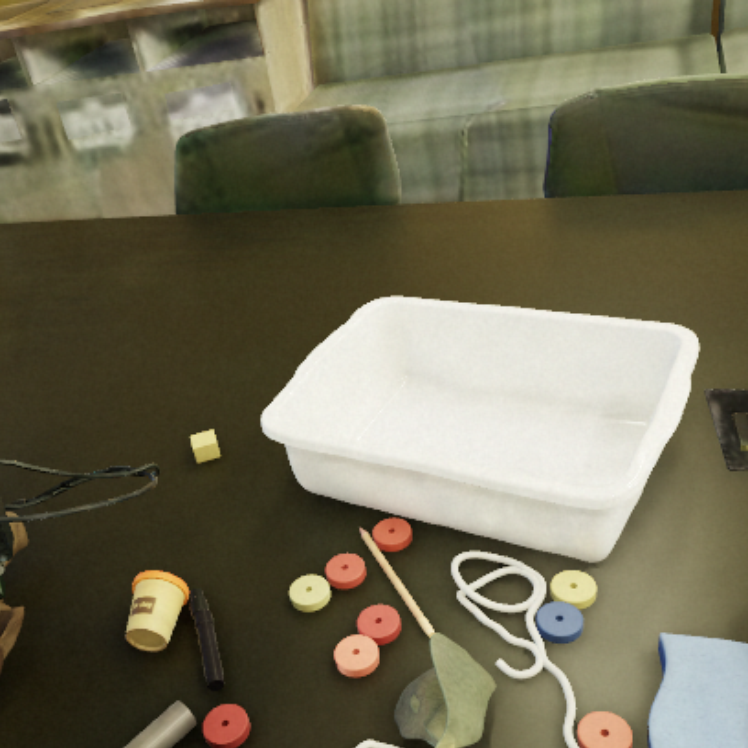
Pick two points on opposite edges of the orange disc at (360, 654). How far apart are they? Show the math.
Real size ≈ 3.6 cm
Endpoints: (335, 661), (378, 650)
Size in the image = √((378 − 335)² + (661 − 650)²) = 44 px
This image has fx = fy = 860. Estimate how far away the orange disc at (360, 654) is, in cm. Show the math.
Depth = focal length × real size ÷ size in the image = 860 × 3.6 ÷ 44 = 70.4 cm
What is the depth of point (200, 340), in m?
1.217
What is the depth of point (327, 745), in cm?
65.4
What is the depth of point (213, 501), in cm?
91.8
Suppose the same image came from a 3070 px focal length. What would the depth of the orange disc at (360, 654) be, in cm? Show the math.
Depth = focal length × real size ÷ size in the image = 3070 × 3.6 ÷ 44 = 251.2 cm
